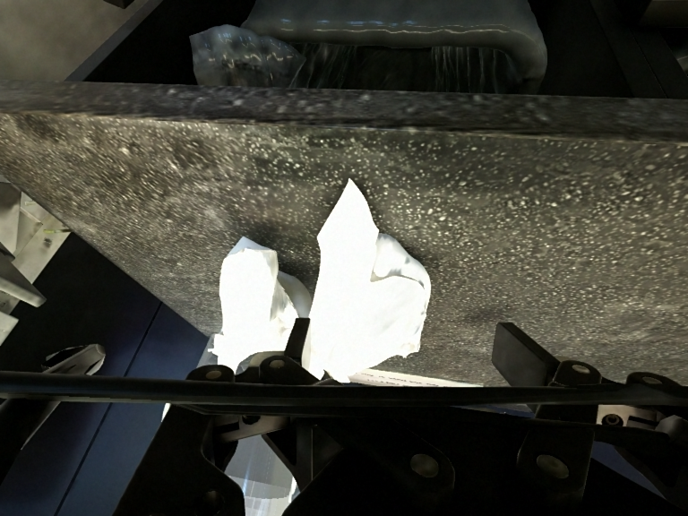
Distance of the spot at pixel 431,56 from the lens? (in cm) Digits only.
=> 86.4
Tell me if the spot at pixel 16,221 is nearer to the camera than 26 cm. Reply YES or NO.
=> NO
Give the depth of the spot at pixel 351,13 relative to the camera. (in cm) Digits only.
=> 32.8
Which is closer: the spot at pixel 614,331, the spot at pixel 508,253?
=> spot at pixel 508,253
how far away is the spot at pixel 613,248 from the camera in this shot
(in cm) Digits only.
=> 21.3
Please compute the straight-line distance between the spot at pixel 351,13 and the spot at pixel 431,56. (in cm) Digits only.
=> 64.3
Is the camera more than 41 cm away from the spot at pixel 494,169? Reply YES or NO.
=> NO
